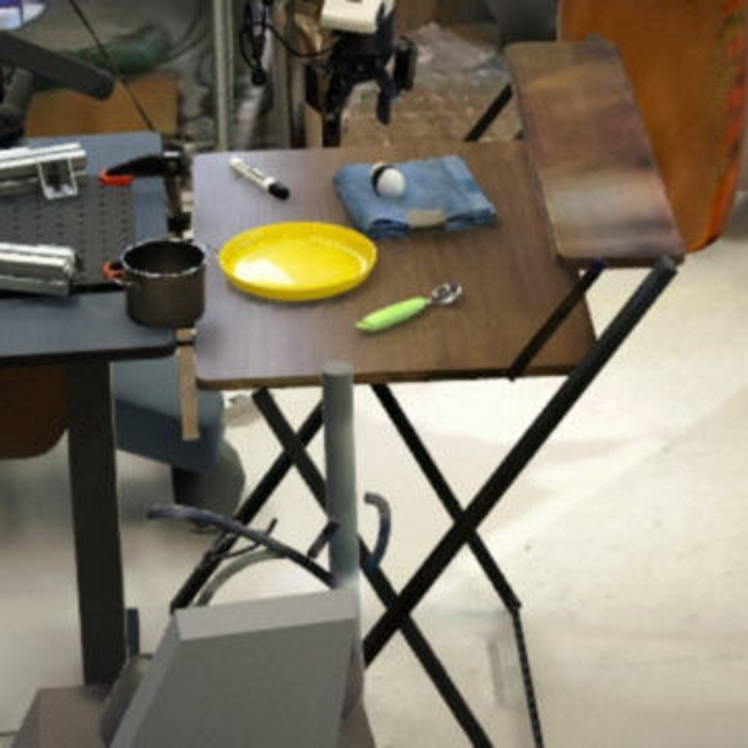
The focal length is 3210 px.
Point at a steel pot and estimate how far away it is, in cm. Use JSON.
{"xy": [177, 296], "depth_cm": 353.6}
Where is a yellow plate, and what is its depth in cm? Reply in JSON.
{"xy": [277, 275], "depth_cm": 372.9}
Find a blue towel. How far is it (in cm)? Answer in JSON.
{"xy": [458, 202], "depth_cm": 385.5}
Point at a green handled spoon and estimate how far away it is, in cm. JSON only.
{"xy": [368, 325], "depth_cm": 359.3}
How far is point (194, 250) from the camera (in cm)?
359.1
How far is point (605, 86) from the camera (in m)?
3.889
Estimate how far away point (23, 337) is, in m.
3.550
